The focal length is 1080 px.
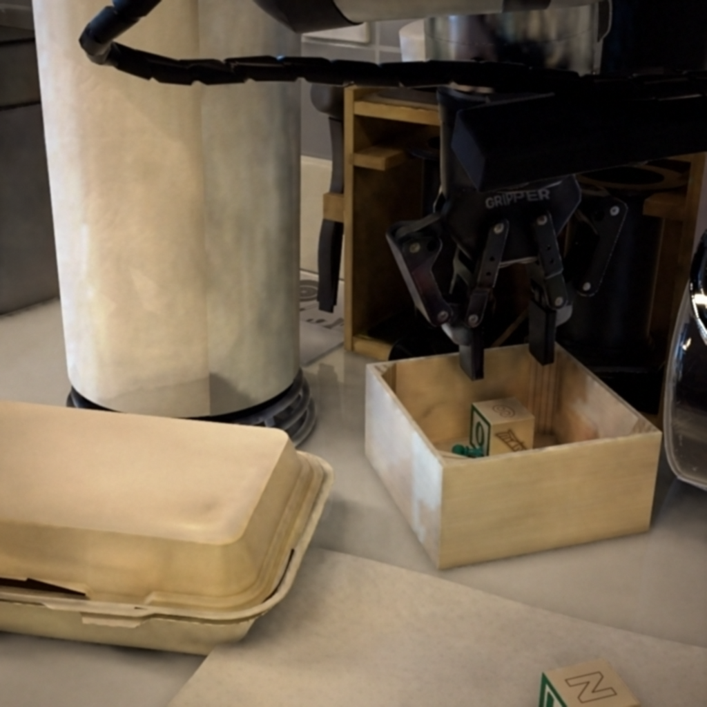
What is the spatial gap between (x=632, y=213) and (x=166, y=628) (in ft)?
1.28

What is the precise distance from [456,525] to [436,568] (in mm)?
29

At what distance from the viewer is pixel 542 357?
650mm

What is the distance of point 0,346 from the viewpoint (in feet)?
2.75

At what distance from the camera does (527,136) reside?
1.578 feet

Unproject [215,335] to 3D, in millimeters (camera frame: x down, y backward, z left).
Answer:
(-11, -627, 80)

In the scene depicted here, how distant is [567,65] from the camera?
530 millimetres

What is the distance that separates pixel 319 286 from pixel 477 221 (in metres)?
0.27

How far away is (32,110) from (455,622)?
21.98 inches

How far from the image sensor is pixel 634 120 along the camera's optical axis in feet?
1.61

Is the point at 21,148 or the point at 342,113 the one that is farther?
the point at 21,148

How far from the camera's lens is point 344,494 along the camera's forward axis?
0.64 m

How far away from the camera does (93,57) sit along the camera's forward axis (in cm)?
43.4

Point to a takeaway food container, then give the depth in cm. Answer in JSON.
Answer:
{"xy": [117, 493], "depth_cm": 51.1}

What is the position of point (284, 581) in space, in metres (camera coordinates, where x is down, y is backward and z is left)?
(0.105, -0.496, 0.032)

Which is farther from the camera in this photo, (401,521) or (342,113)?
(342,113)

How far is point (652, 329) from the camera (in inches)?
31.56

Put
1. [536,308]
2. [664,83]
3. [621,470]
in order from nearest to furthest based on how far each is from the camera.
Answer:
[664,83], [621,470], [536,308]
